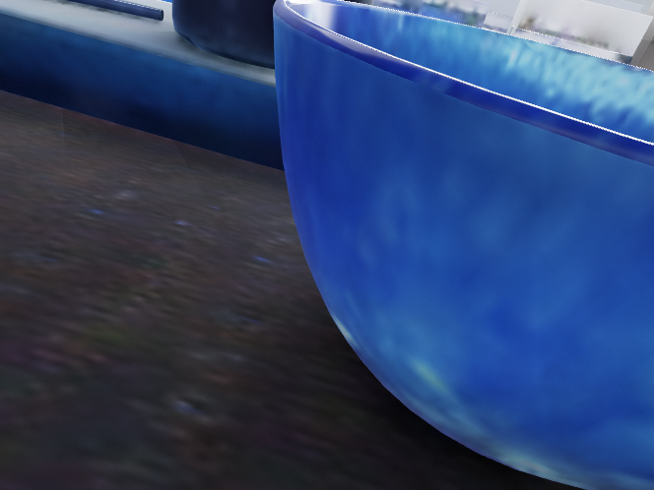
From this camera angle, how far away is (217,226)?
0.13 m

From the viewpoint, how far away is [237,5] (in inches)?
6.57

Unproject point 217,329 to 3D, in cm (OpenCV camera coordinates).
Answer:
(-2.3, 1.8, 9.3)

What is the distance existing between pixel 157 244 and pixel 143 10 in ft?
0.51

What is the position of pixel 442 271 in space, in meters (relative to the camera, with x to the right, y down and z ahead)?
(0.009, 0.002, 0.037)

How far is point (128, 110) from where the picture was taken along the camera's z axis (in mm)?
177

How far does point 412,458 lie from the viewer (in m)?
0.07

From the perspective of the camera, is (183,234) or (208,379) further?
(183,234)

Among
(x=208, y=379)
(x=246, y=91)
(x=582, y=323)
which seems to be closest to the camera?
(x=582, y=323)

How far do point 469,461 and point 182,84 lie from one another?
0.505 ft

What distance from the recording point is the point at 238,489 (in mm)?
64

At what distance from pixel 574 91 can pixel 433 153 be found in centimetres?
9.6

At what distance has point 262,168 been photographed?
0.17 m

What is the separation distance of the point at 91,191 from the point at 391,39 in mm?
93

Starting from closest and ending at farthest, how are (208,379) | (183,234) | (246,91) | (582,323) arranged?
(582,323), (208,379), (183,234), (246,91)

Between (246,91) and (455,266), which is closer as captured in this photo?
(455,266)

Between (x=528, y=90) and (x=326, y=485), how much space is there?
99 mm

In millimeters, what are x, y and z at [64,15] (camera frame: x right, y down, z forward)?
(-108, -93, 188)

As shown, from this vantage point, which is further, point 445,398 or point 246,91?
point 246,91

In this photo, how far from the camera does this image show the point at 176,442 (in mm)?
69

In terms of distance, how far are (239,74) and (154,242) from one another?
3.10 inches

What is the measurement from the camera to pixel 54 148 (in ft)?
0.49

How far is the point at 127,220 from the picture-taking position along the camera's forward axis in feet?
0.40
